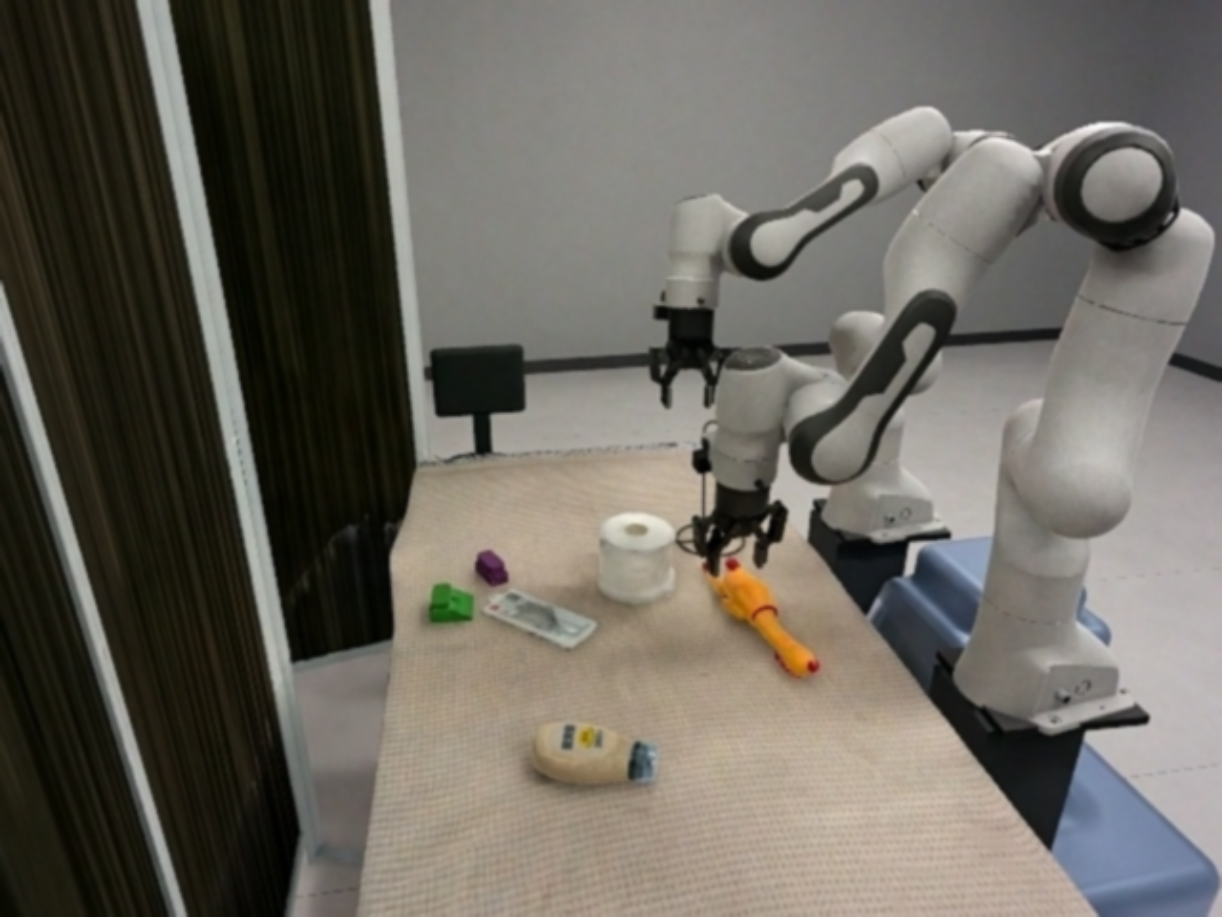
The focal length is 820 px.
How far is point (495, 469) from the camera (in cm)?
181.3
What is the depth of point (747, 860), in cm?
87.0
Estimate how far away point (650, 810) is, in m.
0.932
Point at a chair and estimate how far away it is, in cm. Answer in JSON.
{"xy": [468, 377], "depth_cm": 230.1}
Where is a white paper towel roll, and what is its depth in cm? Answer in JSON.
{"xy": [632, 551], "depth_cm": 128.5}
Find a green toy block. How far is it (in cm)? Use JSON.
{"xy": [455, 610], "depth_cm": 126.8}
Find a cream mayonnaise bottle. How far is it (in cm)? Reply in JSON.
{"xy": [598, 765], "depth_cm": 95.0}
